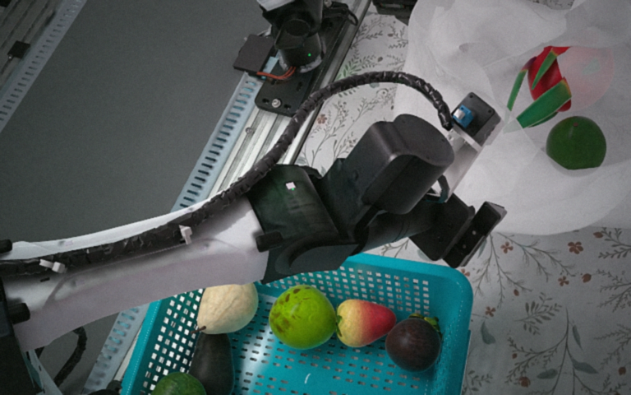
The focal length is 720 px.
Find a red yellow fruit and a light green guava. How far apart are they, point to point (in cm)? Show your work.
Red yellow fruit: at (366, 322), depth: about 82.0 cm
Light green guava: at (300, 319), depth: about 81.2 cm
Difference in the image plane: about 7.5 cm
Depth difference = 82.0 - 81.2 = 0.8 cm
Straight-line distance = sqrt(difference in the image plane^2 + depth difference^2) = sqrt(7.5^2 + 0.8^2) = 7.5 cm
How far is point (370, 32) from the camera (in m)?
1.060
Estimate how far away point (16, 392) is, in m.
0.509
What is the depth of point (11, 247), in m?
0.486
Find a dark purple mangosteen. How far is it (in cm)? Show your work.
Position in the image: (425, 334)
Edges: (408, 371), (418, 313)
Apparent span = sqrt((418 - 408)^2 + (371 - 313)^2) = 59 px
Physical span: about 6.7 cm
Depth = focal length * physical span / apparent span = 720 * 6.7 / 59 = 81.8 cm
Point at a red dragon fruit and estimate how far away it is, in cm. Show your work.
Position in the image: (556, 100)
Edges: (537, 56), (539, 124)
Apparent span = sqrt((539 - 537)^2 + (124 - 56)^2) = 68 px
Physical span: about 8.4 cm
Depth = focal length * physical span / apparent span = 720 * 8.4 / 68 = 88.9 cm
